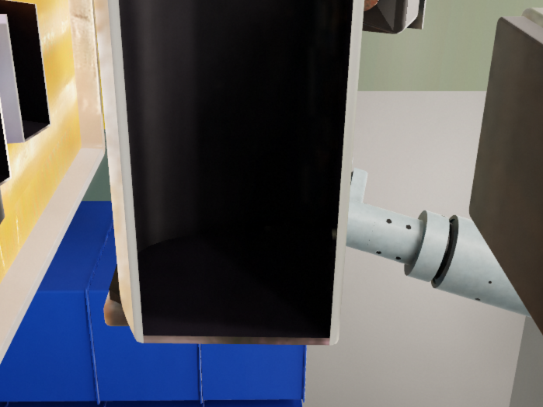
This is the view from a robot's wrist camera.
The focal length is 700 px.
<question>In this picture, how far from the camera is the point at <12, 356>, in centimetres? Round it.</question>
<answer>175 centimetres.</answer>
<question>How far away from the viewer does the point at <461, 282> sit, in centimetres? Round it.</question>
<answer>65 centimetres.</answer>
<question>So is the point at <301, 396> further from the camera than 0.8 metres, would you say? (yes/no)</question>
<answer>Yes.</answer>
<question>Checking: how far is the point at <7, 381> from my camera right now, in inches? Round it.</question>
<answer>70 inches.</answer>
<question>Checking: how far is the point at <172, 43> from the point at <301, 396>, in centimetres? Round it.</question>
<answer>181 centimetres.</answer>
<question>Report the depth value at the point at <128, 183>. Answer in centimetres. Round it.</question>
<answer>9 centimetres.</answer>
